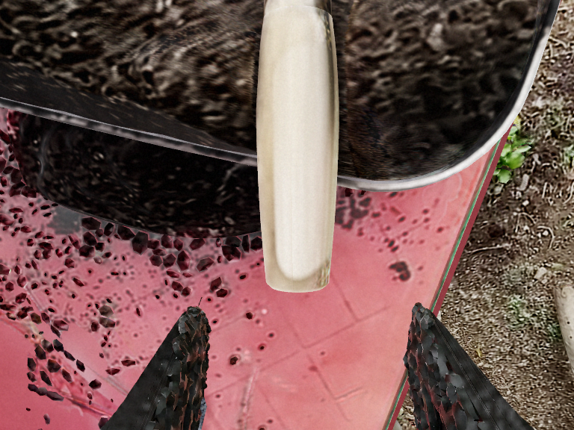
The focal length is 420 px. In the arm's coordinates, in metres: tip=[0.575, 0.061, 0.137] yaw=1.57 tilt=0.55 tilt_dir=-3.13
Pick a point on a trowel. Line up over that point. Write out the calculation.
Trowel: pixel (291, 128)
Spot straight below the gripper: (301, 262)
Offset right in the picture ≈ -0.004 m
Offset up in the picture ≈ 0.050 m
Picture right, in the arm's axes = (cos(yaw), sin(yaw)) = (cos(1.57), sin(1.57)) = (0.001, 1.000)
Picture up, in the arm's axes = (-sin(yaw), cos(yaw)) = (-1.000, 0.001)
Move = offset right × picture right + offset up × picture up = -0.004 × (0.001, 1.000) + 0.050 × (-1.000, 0.001) = (-0.050, -0.004) m
Target = tip + move = (0.575, 0.061) + (-0.050, -0.004) = (0.525, 0.057) m
Distance to move = √((-0.050)² + (-0.004)²) = 0.050 m
Already lined up (within 0.02 m)? 0.050 ≥ 0.02, so no
